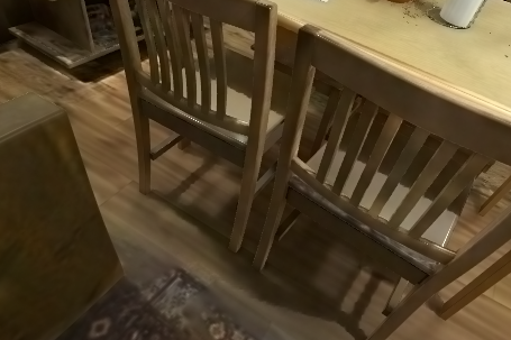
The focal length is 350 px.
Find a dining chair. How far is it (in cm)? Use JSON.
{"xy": [218, 97], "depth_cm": 87.3}
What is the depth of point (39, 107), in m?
0.66
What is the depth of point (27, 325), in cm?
86.6
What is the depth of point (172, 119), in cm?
106.8
